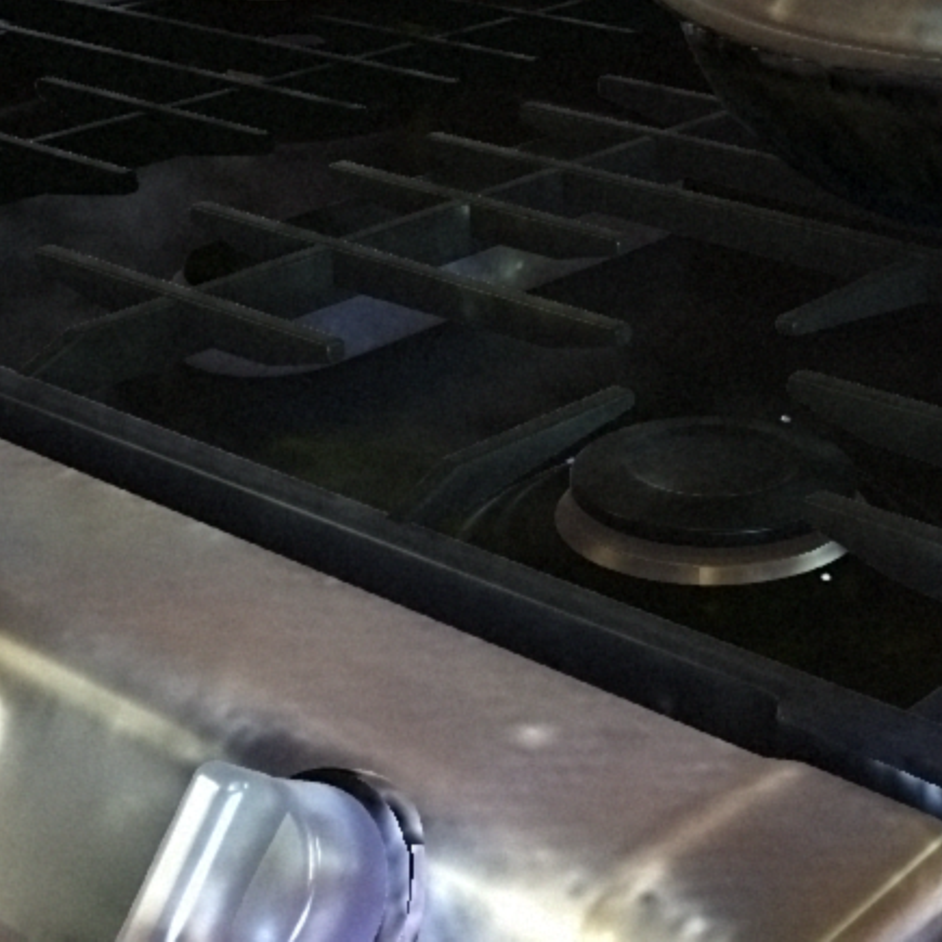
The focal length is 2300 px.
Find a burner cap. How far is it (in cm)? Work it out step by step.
Location: (765, 468)
Edge pixels: (569, 481), (857, 481)
Size in pixels = 857 - 569 = 288 px
Real size ≈ 7.5 cm
Depth = focal length × real size / size in pixels = 2300 × 7.5 / 288 = 59.9 cm
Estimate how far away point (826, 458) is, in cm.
60.9
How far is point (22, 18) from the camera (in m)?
1.000
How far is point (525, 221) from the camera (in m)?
0.703
